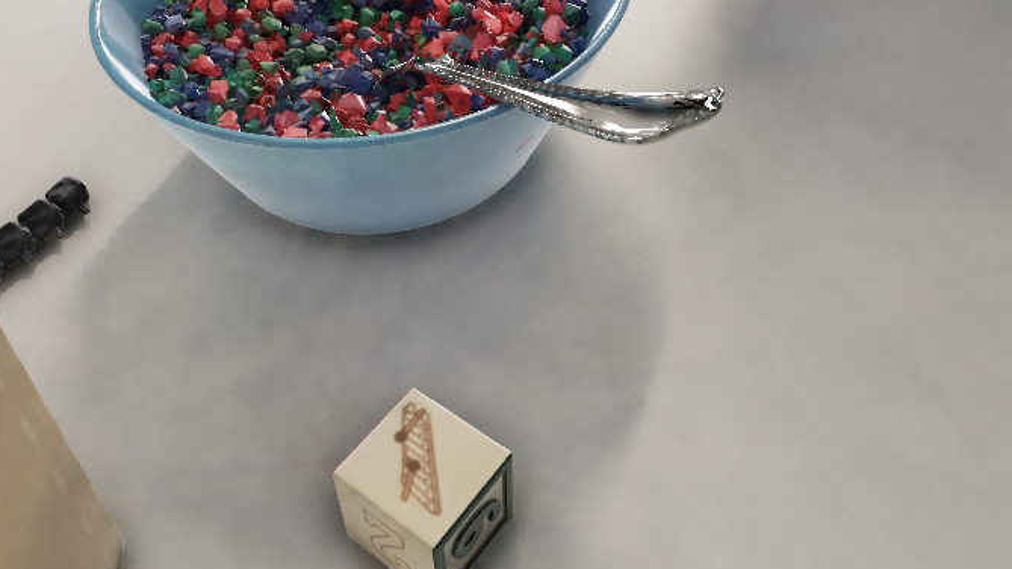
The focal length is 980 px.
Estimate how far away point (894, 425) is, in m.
0.258
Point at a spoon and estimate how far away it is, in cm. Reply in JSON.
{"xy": [593, 106], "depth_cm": 23.5}
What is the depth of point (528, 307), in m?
0.296
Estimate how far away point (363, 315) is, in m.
0.298
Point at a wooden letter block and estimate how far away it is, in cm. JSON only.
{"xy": [422, 510], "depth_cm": 21.8}
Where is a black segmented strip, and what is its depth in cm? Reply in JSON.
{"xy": [74, 191], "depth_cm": 33.5}
